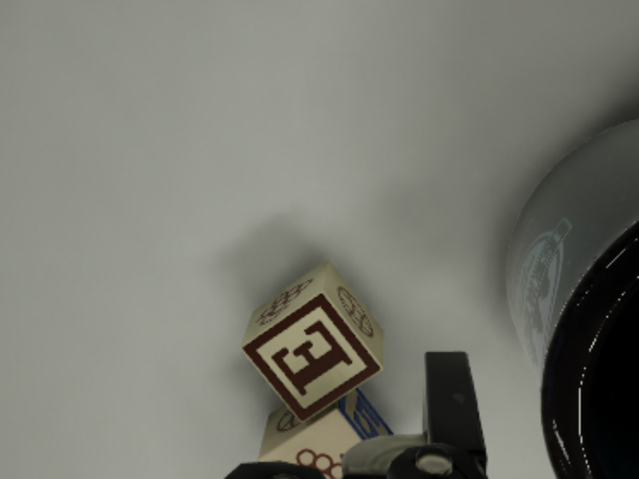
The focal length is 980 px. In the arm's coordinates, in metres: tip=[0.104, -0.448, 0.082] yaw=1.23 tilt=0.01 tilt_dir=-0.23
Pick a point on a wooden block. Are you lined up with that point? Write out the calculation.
Wooden block: at (337, 352)
Spot straight below the gripper: (490, 209)
Offset right in the picture: about -0.044 m
Offset up in the picture: about -0.035 m
Picture right, in the arm's axes = (cos(yaw), sin(yaw)) = (cos(1.23), sin(1.23)) = (0.334, 0.942)
Picture up, in the arm's axes = (-sin(yaw), cos(yaw)) = (-0.942, 0.334)
Move = offset right * picture right + offset up * picture up = -0.044 * (0.334, 0.942) + (-0.035) * (-0.942, 0.334) = (0.018, -0.053) m
Goal = tip + move = (0.104, -0.448) + (0.018, -0.053) = (0.122, -0.501) m
Length of the move = sqrt(0.018^2 + (-0.053)^2) = 0.056 m
Lined up (within 0.02 m)? 0.056 >= 0.02, so no
